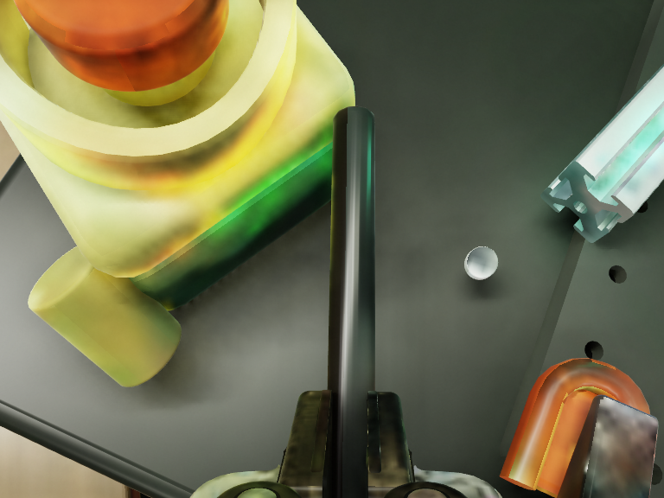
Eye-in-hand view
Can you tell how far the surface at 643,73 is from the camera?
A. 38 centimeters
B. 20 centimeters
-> B
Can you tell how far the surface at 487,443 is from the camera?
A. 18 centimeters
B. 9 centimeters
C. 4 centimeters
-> A
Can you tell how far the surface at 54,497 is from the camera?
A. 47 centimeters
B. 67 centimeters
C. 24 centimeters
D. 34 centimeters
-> D
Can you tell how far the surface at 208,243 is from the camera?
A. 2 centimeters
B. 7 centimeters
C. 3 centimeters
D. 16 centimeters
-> D
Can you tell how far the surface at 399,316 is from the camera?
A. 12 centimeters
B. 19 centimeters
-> B
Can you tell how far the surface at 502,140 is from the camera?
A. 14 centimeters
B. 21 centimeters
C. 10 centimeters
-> B
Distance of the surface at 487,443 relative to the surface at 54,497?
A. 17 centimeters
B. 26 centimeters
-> B
